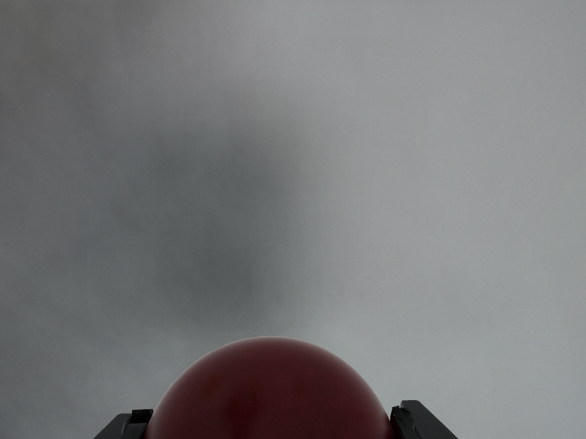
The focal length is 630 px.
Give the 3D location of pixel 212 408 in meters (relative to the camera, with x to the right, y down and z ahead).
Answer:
(-0.010, 0.023, 0.076)

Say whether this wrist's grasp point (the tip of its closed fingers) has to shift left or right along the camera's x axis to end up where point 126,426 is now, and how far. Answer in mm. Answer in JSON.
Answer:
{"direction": "left", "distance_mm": 20}

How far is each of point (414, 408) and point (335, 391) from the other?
0.018 m

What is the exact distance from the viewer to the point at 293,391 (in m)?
0.077

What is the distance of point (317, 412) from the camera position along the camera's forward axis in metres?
0.076

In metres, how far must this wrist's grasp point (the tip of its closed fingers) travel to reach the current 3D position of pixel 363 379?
0.019

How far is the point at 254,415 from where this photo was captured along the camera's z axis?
74 millimetres

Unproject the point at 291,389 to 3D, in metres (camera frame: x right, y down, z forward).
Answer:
(0.000, 0.021, 0.077)

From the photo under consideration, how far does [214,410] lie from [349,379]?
1.9cm

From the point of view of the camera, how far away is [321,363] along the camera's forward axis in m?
0.083

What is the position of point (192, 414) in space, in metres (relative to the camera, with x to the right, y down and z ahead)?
(-0.012, 0.024, 0.077)

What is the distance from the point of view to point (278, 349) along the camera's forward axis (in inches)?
3.29

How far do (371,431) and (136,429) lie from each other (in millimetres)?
33

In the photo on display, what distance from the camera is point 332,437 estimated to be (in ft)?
0.245

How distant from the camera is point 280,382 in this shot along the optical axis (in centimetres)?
7.8

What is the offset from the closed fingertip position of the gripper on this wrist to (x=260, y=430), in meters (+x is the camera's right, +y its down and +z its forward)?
(-0.001, -0.009, -0.023)

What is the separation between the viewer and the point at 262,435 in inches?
2.87

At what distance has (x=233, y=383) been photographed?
78mm

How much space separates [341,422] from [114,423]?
0.035 meters
